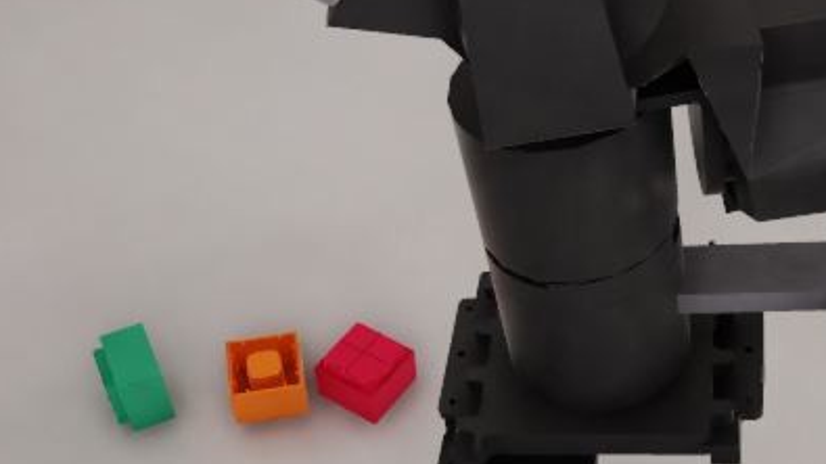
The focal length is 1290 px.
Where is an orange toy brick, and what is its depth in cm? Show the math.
Position in the image: (279, 379)
Edges: (259, 336), (272, 419)
Size in the image = sqrt((272 - 259)**2 + (419 - 336)**2) = 84 px
True size ~ 3.8 cm
Depth = focal length * true size / size in the image = 1290 * 3.8 / 84 = 58.4 cm
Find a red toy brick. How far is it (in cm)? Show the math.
Position in the image: (358, 381)
Edges: (328, 351), (403, 392)
Size in the image = sqrt((403 - 328)**2 + (392 - 351)**2) = 85 px
True size ~ 3.9 cm
Depth = focal length * true size / size in the image = 1290 * 3.9 / 85 = 59.2 cm
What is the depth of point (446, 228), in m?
0.645
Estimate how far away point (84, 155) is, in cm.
68.5
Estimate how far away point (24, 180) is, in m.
0.673
